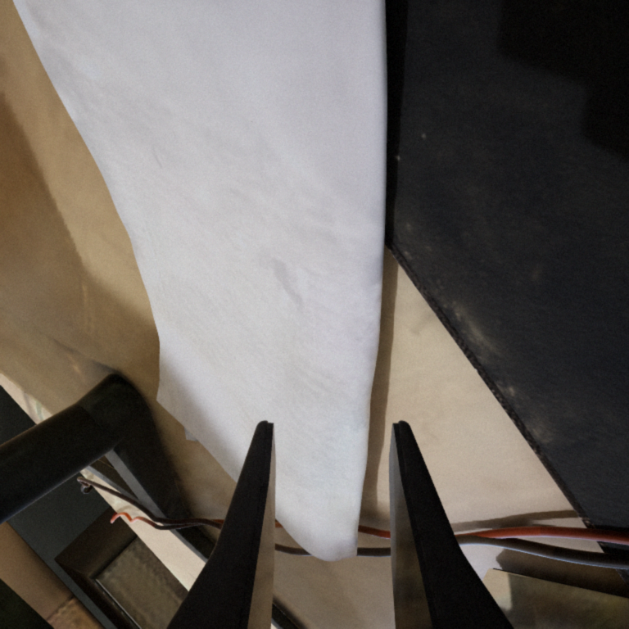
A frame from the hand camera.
Moving forward 5 centimetres along where it's aimed, does the hand stay short of the dark cable located at [611, 559]? True or false?
false
What depth does the camera see the red mouse cable located at [555, 532] at? Give it in cm. Spell it out.
twenty-one centimetres
What's the lateral misalignment of the red mouse cable located at [555, 532] relative to the jaws? Give it in cm. Spell it out.
right: eight centimetres
How deep is pixel [193, 103] relative to the fingertips, in the gripper's pointing direction? Give it in cm. Spell it out.
nine centimetres
